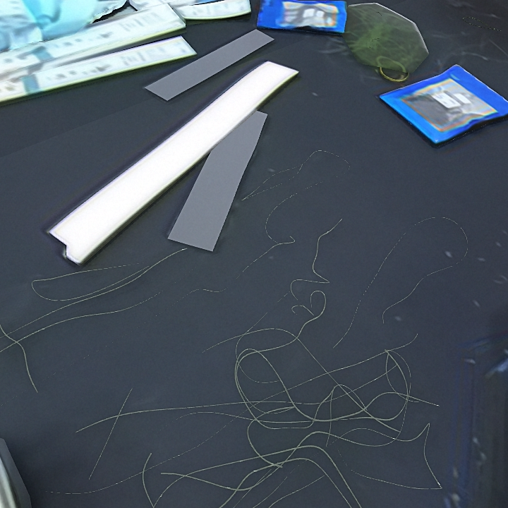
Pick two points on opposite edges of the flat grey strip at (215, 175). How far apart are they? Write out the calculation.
Actual size ≈ 4.3 cm
Edge pixels: (201, 170), (238, 185)
Apparent size = √((238 - 201)² + (185 - 170)²) = 40 px
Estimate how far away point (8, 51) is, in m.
0.484
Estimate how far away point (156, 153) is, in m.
0.395
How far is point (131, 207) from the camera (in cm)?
35.2
